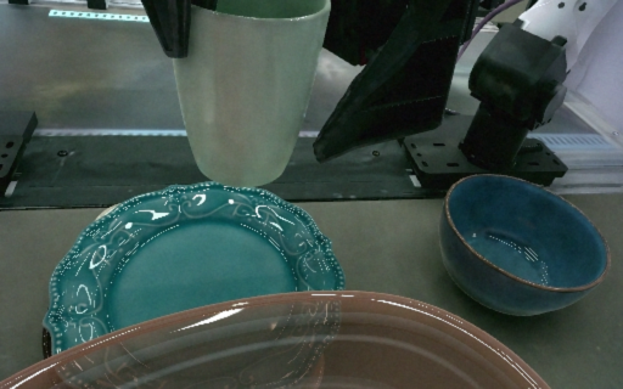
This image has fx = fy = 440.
- Can you see whether the blue bowl at <515, 223> or the green cup at <233, 94> is farther from the camera?
= blue bowl
- Can you see whether the surface at <57, 311> or the surface at <533, 231> is farther from the camera?
= surface at <533, 231>
- Can you see whether the surface at <246, 159> or the surface at <291, 195> is farther from the camera?
= surface at <291, 195>
- Can you see whether the surface at <612, 330> or the surface at <487, 156> is farther from the camera?
= surface at <487, 156>
- Is the surface at <527, 125> more distant from the camera than 90 centimetres?
= no
- Let me check the distance from the green cup at <233, 94> to the surface at <246, 159>. (Unit: cm)
= 4.2
